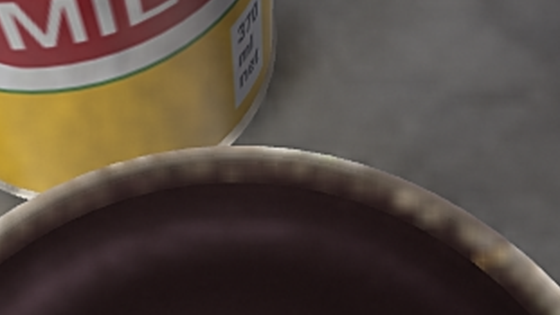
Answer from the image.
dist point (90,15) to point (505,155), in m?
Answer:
Estimated: 0.090 meters.
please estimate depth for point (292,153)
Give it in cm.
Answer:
9.5 centimeters, roughly.
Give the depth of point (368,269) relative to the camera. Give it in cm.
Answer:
About 9.2 centimeters.
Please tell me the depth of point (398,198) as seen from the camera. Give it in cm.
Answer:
Approximately 9.4 centimeters.
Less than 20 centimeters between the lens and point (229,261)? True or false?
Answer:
True.
